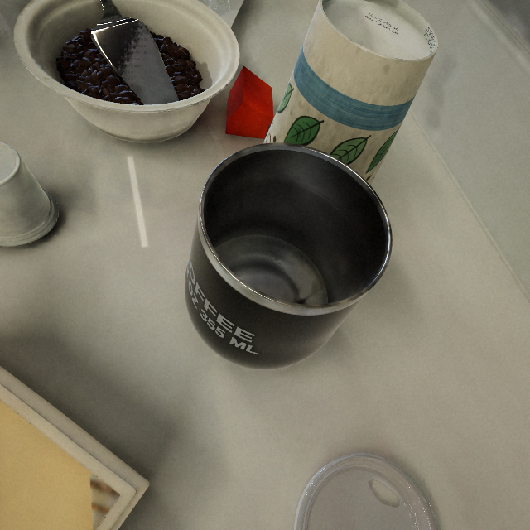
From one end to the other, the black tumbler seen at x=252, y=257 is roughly 108 mm.
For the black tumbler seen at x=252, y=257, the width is 76 mm.
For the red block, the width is 41 mm.
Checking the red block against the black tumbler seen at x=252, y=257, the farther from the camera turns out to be the red block.
